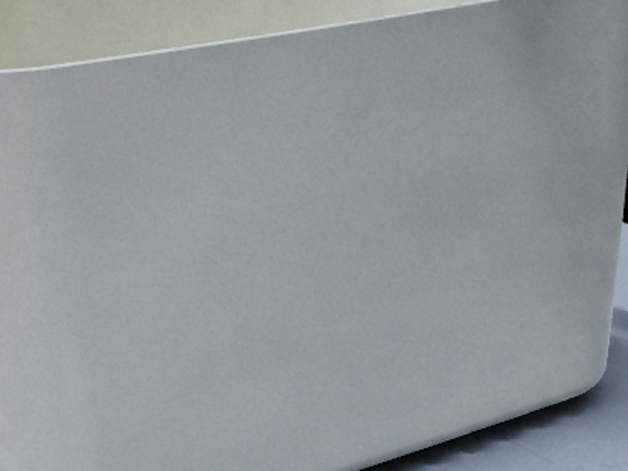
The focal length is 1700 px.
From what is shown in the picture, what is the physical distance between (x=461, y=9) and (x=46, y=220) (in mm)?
139

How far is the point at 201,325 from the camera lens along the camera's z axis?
46.9 centimetres

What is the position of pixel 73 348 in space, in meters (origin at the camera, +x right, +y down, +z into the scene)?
(-0.064, 0.030, 0.449)

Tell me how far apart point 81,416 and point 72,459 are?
0.50 inches

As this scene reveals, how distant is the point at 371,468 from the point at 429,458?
2.0 centimetres

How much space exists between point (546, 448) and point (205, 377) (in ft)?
0.44

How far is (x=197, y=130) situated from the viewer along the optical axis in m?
0.45

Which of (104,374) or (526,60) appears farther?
(526,60)

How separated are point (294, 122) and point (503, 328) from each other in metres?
0.12

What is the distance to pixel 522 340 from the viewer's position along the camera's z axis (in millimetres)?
547

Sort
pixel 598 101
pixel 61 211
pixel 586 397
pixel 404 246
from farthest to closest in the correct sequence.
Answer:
pixel 586 397, pixel 598 101, pixel 404 246, pixel 61 211

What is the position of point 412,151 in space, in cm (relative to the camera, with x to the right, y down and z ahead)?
(2.9, -2.4, 49.6)

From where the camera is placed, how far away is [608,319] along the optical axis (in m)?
0.58

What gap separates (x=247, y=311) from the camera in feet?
1.56

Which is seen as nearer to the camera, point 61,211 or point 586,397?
point 61,211

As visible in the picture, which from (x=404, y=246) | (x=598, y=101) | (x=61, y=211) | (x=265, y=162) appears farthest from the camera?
(x=598, y=101)

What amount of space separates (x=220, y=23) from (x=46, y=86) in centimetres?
24.1

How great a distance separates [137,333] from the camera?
1.503ft

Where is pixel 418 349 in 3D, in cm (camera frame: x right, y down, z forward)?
(3.2, 3.5, 52.0)

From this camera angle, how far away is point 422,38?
0.49 m

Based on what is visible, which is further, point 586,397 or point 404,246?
point 586,397

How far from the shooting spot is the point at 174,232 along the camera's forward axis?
45.6cm

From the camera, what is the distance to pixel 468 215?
1.694ft
